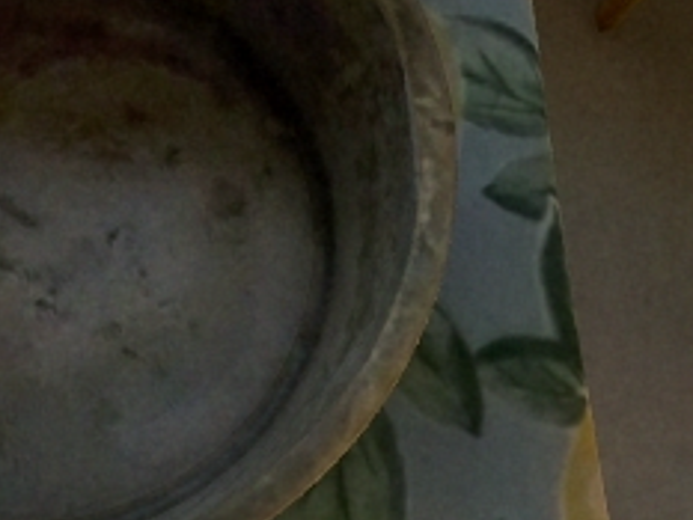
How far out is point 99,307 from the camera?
0.200m

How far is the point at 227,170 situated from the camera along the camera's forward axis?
21.8cm

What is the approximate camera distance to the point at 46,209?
0.204m

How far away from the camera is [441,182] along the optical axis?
16.8cm

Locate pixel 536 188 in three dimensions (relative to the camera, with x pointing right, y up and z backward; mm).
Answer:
(48, 19, -242)

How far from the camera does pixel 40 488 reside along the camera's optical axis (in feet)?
0.607

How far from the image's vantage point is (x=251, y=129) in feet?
0.733

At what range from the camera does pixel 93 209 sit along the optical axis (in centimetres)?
20.6

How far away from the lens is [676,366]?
1096 mm

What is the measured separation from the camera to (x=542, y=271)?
23.5 centimetres
